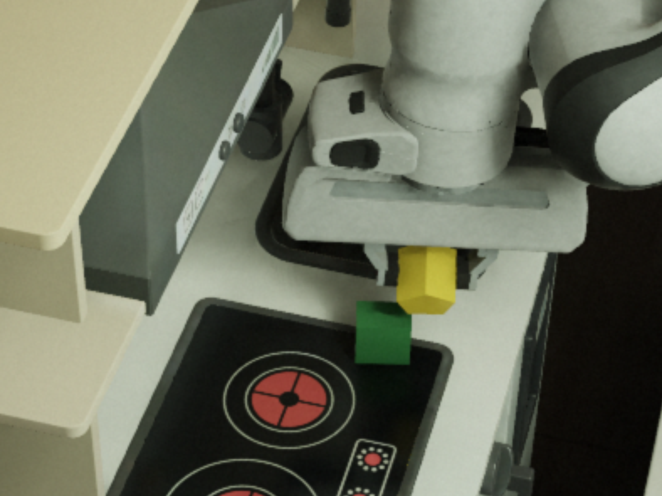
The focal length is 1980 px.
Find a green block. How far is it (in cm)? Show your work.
Location: (373, 338)
Endpoints: (382, 363), (384, 301)
Size in the image = √((384 − 382)² + (363 − 301)²) = 62 px
Real size ≈ 4.4 cm
Depth = focal length × real size / size in the image = 1980 × 4.4 / 62 = 140.5 cm
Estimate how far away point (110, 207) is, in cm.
107.4
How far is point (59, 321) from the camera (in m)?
1.051
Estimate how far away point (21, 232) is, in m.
0.906
